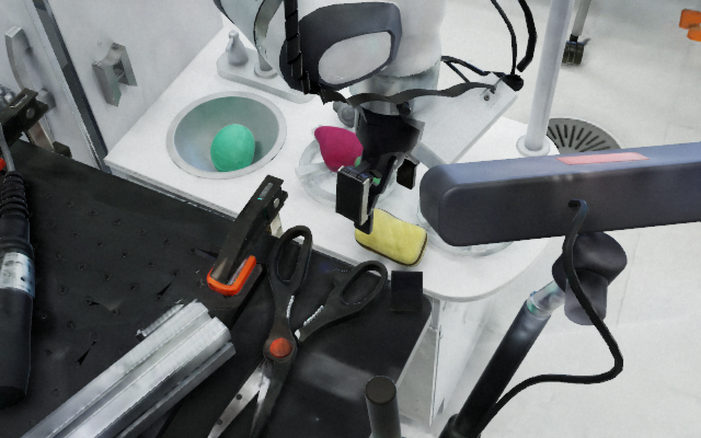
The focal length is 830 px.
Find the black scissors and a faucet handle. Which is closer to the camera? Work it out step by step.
Black scissors: pixel (269, 381), depth: about 62.2 cm
Faucet handle: pixel (237, 50), depth: about 118.5 cm
Compare the depths: 62.2 < 118.5
Closer: black scissors
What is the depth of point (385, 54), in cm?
70.3
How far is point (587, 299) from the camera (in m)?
0.36
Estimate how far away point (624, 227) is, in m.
0.39
